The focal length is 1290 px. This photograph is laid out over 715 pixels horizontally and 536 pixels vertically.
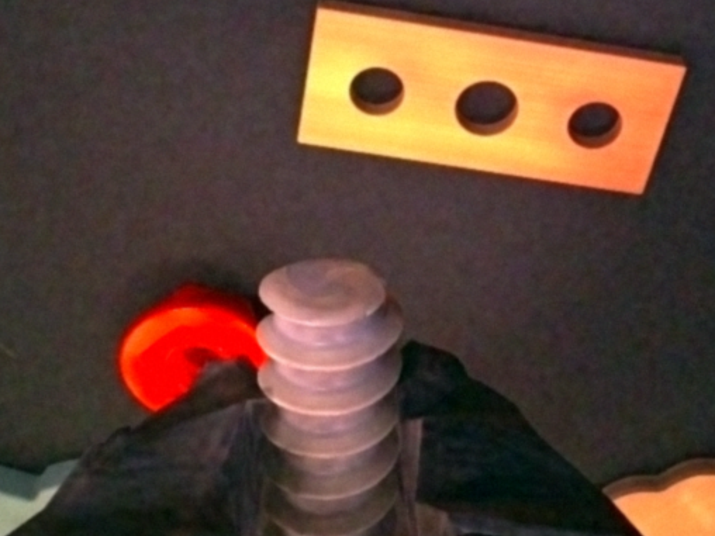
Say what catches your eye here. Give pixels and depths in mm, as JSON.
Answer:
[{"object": "blue-headed bolt", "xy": [318, 450], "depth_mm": 101}, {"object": "short strip", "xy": [642, 89], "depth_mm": 246}]

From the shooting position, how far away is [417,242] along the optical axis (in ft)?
0.906

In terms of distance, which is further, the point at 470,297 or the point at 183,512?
the point at 470,297

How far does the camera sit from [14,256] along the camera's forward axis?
0.282 metres

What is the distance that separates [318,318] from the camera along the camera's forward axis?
9.6cm

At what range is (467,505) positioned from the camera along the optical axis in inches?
3.43

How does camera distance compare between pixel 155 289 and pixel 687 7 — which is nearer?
pixel 687 7

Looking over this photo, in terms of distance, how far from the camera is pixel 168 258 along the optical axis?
0.922ft

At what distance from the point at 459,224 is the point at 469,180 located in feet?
0.037

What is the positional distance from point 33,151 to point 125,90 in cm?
2.5

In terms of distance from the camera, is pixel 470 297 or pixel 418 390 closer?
pixel 418 390

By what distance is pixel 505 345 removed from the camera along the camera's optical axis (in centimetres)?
29.3

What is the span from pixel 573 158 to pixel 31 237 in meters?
0.116

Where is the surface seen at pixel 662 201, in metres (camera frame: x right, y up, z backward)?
(0.063, 0.014, -0.268)

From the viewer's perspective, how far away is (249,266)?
0.924 ft

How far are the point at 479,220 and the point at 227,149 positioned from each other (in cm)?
5.5

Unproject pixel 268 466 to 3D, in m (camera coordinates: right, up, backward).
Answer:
(-0.007, -0.016, -0.106)

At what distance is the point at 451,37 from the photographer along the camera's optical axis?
240mm
